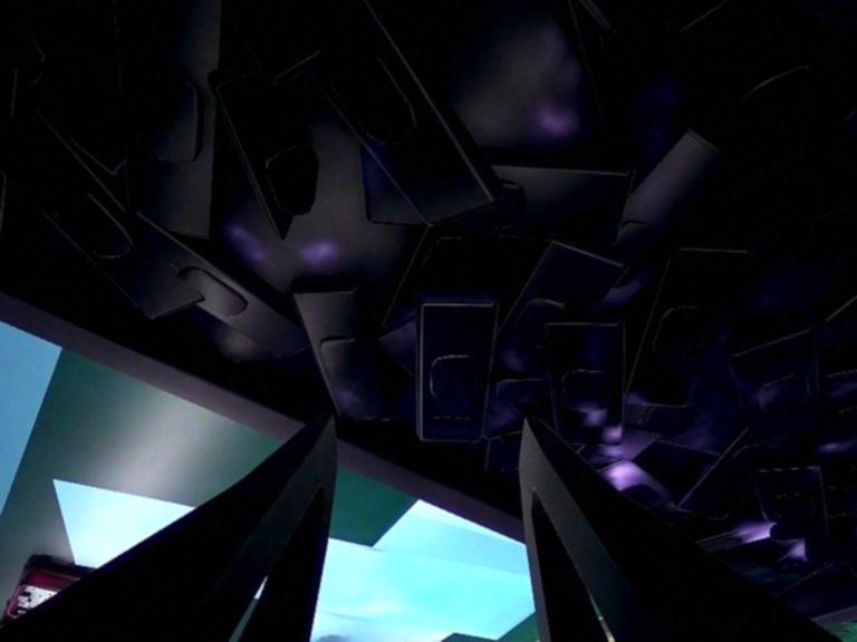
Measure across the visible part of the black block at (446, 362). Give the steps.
Physical size ~ 1.6 cm
Edge pixels: (416, 362), (490, 364)
Apparent size = sqrt((490 - 416)**2 + (364 - 362)**2) = 74 px
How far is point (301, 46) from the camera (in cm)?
8.1
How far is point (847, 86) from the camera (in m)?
0.079
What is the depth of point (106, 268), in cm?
11.1
